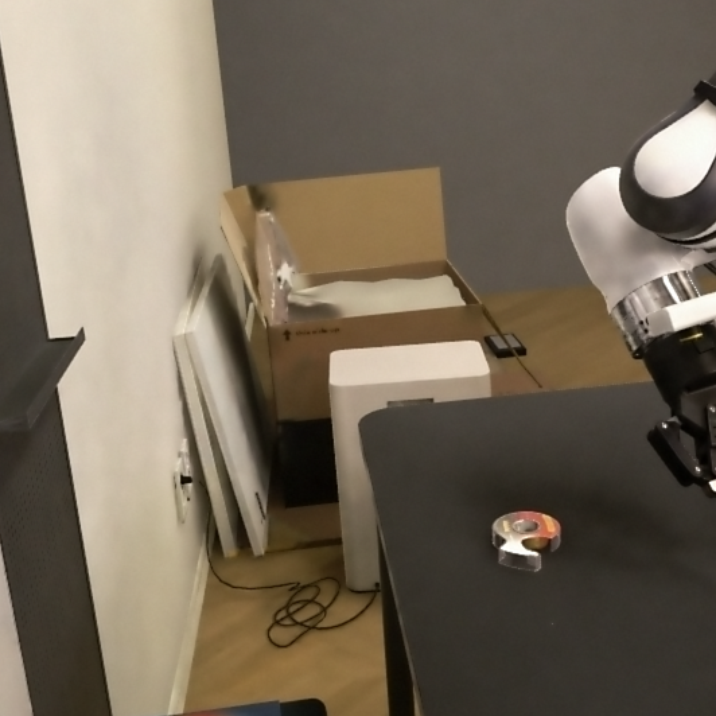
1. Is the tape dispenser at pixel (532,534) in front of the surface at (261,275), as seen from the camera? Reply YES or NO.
YES
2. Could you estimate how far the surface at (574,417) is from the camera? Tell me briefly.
Approximately 1.41 meters.
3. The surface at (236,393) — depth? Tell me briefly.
The camera is 2.83 meters from the surface at (236,393).
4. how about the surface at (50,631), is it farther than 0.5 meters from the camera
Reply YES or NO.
YES
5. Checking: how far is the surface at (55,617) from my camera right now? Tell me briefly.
About 1.35 meters.
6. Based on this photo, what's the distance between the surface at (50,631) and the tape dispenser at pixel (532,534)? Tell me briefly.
About 0.60 meters, straight-line.
